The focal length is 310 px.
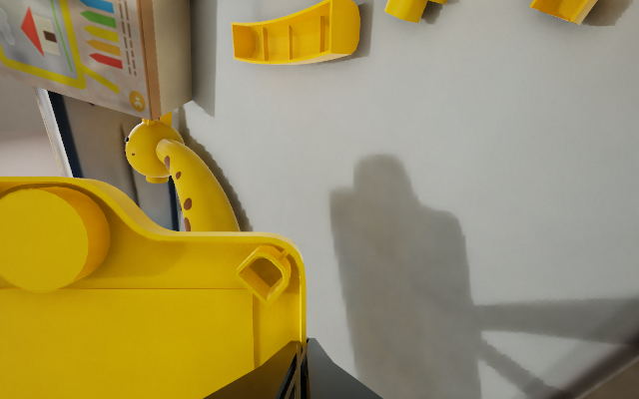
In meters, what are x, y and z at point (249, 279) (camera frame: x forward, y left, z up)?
(0.104, 0.024, -0.027)

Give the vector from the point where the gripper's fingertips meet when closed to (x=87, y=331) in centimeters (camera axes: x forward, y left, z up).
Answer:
(0.1, 8.0, 1.1)

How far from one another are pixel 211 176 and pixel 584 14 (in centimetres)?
27.1

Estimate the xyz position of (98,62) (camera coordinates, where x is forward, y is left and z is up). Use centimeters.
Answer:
(23.6, 16.9, 10.5)

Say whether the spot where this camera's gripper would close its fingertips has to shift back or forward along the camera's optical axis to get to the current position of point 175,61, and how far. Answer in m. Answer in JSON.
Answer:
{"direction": "forward", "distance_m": 0.147}

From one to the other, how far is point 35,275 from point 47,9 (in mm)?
225

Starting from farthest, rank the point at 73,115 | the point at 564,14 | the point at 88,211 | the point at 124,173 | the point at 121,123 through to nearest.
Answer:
the point at 124,173 → the point at 121,123 → the point at 73,115 → the point at 88,211 → the point at 564,14

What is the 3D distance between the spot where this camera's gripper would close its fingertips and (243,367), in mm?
24

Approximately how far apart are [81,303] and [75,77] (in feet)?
0.724

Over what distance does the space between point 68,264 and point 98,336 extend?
0.032 meters

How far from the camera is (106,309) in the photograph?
0.112 meters

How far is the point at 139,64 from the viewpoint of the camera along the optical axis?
230 millimetres

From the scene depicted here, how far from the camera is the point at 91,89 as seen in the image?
250 mm

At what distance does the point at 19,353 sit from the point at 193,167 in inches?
7.53

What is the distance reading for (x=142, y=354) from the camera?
11.4cm

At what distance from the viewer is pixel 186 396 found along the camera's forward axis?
11.6cm

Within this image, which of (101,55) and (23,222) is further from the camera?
(101,55)

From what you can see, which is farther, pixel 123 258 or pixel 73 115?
pixel 73 115

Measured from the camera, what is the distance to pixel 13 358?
11.4 centimetres

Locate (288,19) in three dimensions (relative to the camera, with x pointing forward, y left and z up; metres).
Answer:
(0.144, 0.015, 0.084)

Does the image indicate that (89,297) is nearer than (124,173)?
Yes

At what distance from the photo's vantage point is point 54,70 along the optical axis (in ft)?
0.813

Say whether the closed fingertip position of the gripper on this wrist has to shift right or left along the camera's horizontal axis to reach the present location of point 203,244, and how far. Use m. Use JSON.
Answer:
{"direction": "left", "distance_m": 0.037}

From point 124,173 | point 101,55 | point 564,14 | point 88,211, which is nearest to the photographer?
point 564,14

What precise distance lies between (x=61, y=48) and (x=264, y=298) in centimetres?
26.8

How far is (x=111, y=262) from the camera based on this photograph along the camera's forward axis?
0.366 ft

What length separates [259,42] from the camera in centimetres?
19.1
